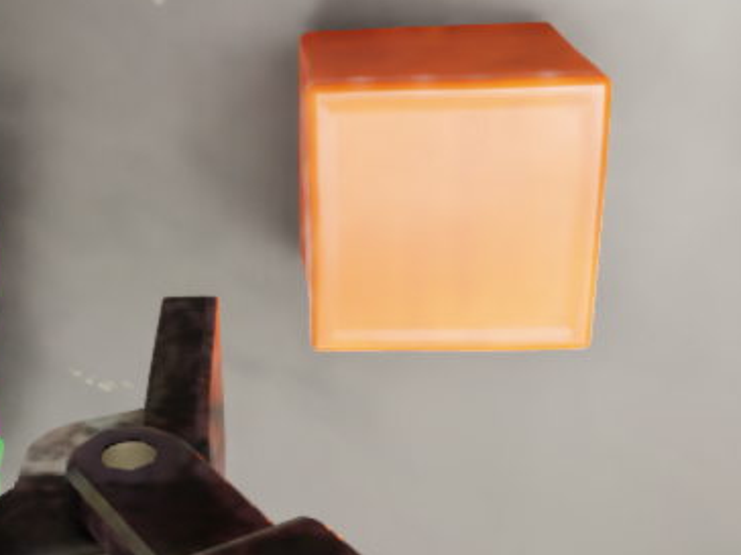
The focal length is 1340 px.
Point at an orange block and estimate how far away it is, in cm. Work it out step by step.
Pixel: (414, 147)
Opposite edges: (299, 187), (604, 187)
Apparent size = 604 - 299 = 305 px
True size ≈ 4.8 cm
Distance from the camera = focal length × true size / apparent size = 1340 × 4.8 / 305 = 21.1 cm
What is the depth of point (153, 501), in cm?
11.3
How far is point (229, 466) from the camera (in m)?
0.288
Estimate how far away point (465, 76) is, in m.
0.211
